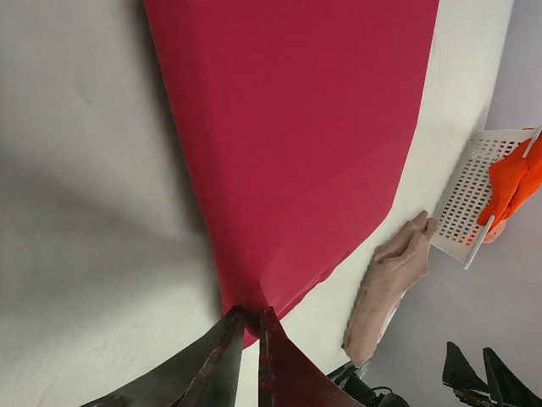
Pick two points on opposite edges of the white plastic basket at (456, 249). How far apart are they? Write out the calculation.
Actual size ≈ 30.8 cm
Edge pixels: (444, 251), (509, 129)
Apparent size = √((509 − 444)² + (251 − 129)²) = 138 px
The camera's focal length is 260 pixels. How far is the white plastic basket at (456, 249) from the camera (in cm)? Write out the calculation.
Distance from the camera = focal length × actual size ÷ apparent size = 260 × 30.8 ÷ 138 = 58.0 cm
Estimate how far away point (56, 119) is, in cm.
7.6
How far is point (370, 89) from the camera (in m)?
0.145
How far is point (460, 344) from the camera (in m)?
0.748
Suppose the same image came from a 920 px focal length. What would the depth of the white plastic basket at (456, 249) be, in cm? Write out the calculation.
Distance from the camera = focal length × actual size ÷ apparent size = 920 × 30.8 ÷ 138 = 205.3 cm
